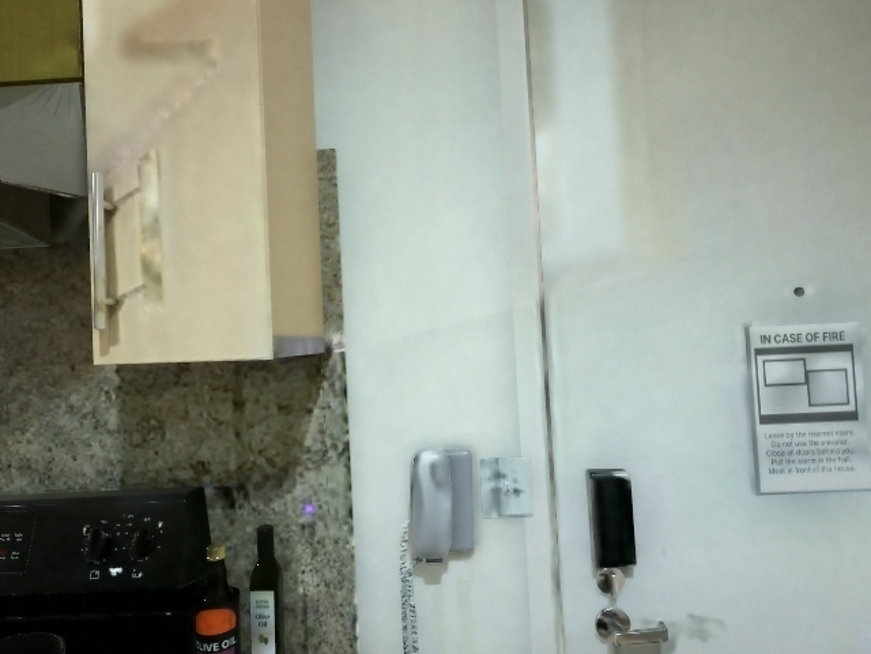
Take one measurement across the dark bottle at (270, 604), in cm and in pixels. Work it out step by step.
Real size: about 6.0 cm
Edge pixels: (249, 605), (284, 604)
Apparent size = sqrt((284 - 249)^2 + (605 - 604)^2) = 35 px
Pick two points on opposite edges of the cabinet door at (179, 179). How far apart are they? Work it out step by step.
Real size: about 21.8 cm
Edge pixels: (88, 182), (266, 177)
Apparent size = sqrt((266 - 88)^2 + (182 - 177)^2) = 178 px
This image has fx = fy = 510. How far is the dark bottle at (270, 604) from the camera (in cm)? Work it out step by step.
Depth = focal length * real size / apparent size = 510 * 6.0 / 35 = 87.4 cm
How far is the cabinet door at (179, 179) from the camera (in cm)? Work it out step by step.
Depth = focal length * real size / apparent size = 510 * 21.8 / 178 = 62.5 cm
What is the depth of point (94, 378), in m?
0.99
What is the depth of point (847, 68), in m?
0.97
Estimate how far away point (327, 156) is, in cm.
98.6
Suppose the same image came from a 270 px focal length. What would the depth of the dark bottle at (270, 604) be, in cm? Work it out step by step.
Depth = focal length * real size / apparent size = 270 * 6.0 / 35 = 46.3 cm
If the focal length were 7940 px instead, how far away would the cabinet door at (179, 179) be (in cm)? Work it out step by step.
Depth = focal length * real size / apparent size = 7940 * 21.8 / 178 = 972.4 cm
